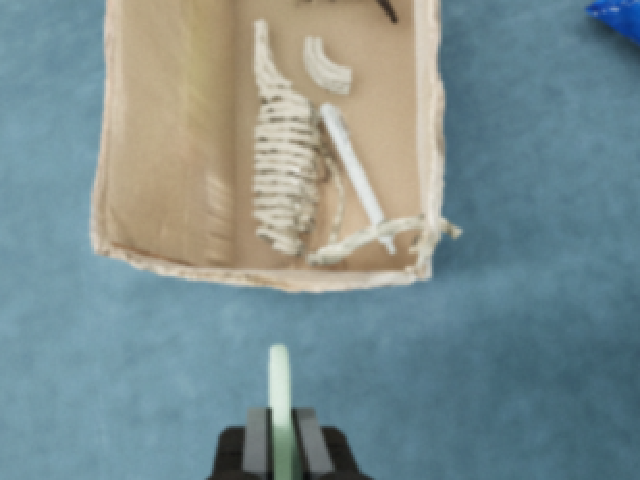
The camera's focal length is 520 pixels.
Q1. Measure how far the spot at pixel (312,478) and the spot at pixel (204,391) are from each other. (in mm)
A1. 258 millimeters

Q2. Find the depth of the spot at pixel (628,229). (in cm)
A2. 32.5 centimeters

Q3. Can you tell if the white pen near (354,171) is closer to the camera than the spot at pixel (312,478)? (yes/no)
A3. no

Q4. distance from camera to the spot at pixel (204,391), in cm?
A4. 35.1 centimeters

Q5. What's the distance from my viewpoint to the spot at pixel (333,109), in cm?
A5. 34.9 centimeters

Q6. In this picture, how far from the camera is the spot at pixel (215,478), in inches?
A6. 4.1 inches

